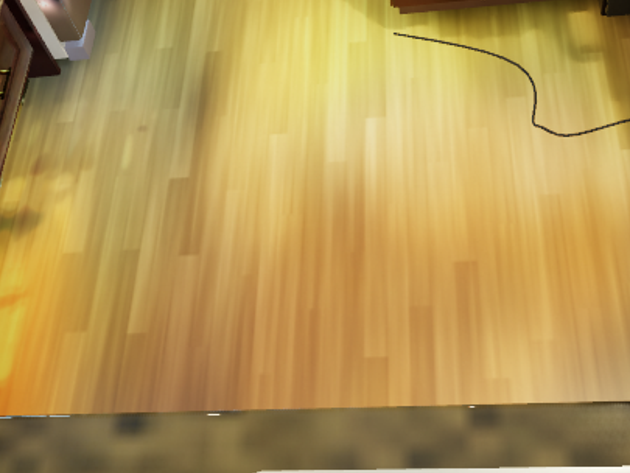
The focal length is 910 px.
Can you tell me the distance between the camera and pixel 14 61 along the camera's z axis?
267.5 centimetres

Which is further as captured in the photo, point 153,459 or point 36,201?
point 36,201

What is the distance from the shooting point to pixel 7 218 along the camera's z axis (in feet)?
8.73

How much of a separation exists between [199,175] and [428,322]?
811 mm

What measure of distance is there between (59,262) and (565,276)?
1363 millimetres

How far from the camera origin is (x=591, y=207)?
2.36 metres

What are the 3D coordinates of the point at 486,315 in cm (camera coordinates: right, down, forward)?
(42.1, 19.3, 225.7)

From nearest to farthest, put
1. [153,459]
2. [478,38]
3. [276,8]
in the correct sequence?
[153,459], [478,38], [276,8]

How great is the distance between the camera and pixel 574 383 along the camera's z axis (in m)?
2.13

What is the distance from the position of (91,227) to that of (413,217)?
2.994 feet

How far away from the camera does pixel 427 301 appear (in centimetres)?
230.3

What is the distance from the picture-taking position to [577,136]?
2486 mm

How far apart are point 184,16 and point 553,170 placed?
131.6 centimetres

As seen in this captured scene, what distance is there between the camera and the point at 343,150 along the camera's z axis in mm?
2592

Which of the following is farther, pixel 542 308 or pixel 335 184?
pixel 335 184

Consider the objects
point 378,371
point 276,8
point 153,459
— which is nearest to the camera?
point 153,459

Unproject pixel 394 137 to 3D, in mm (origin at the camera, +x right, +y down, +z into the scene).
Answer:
(225, -280, 2585)

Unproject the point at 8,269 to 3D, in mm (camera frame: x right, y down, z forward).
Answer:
(-861, 94, 2565)

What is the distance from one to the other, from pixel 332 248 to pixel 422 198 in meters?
0.28

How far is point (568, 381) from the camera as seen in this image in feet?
7.01

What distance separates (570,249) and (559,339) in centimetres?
25.2

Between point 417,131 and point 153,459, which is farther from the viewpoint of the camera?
point 417,131

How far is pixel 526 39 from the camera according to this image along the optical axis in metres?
2.69
